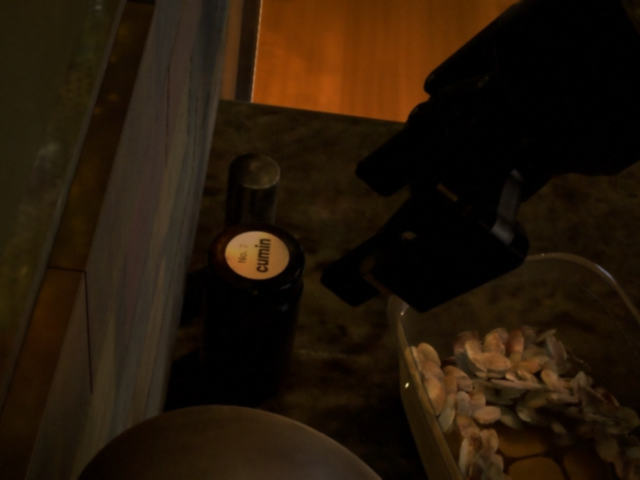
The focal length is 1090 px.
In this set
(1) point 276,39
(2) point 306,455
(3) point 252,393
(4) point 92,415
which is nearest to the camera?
(2) point 306,455

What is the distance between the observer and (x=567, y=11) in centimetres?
37.1

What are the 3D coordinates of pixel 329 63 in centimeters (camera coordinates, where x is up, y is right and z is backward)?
(36.4, 2.0, -224.8)

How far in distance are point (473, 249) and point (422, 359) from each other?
18.0 cm

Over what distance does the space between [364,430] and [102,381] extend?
28.6 centimetres

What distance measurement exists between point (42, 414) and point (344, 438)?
0.36 metres

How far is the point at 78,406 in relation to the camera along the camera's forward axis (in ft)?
0.86

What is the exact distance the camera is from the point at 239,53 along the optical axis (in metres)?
1.33

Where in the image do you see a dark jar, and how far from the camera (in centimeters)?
[257, 342], 53.3 centimeters

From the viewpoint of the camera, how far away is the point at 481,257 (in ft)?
1.27

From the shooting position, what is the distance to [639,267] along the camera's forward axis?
67.2 cm

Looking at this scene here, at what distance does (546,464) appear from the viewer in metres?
0.54

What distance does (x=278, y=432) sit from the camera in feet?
0.76

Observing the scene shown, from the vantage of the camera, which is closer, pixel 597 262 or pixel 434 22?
pixel 597 262

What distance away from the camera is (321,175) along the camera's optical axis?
0.69 m

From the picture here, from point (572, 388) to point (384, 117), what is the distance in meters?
1.62

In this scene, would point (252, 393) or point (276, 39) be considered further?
point (276, 39)

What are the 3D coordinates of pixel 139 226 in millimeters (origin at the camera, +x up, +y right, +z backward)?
(4, -57, -345)
